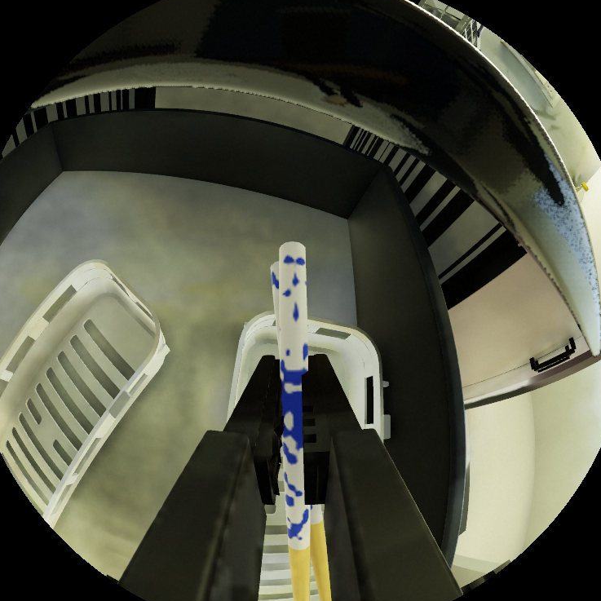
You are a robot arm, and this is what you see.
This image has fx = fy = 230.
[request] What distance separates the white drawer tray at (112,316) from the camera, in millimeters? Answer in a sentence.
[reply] The camera sees the white drawer tray at (112,316) at a depth of 146 millimetres.
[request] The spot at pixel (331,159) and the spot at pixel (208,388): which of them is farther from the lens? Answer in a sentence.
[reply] Of the two, the spot at pixel (331,159) and the spot at pixel (208,388), the farther is the spot at pixel (331,159).
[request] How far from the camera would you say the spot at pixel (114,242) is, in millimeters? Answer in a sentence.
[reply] In camera coordinates, the spot at pixel (114,242) has a depth of 181 millimetres.
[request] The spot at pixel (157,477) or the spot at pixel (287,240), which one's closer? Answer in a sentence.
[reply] Comparing how far the spot at pixel (287,240) and the spot at pixel (157,477) are from the camera, the nearer is the spot at pixel (157,477).
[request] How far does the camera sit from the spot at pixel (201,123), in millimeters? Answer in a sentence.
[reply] The range from the camera to the spot at pixel (201,123) is 192 millimetres.
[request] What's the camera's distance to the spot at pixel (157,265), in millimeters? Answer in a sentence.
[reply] The z-distance from the camera to the spot at pixel (157,265) is 188 millimetres.
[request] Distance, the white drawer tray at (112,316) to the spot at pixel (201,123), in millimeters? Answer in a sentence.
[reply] The distance from the white drawer tray at (112,316) to the spot at pixel (201,123) is 225 millimetres.
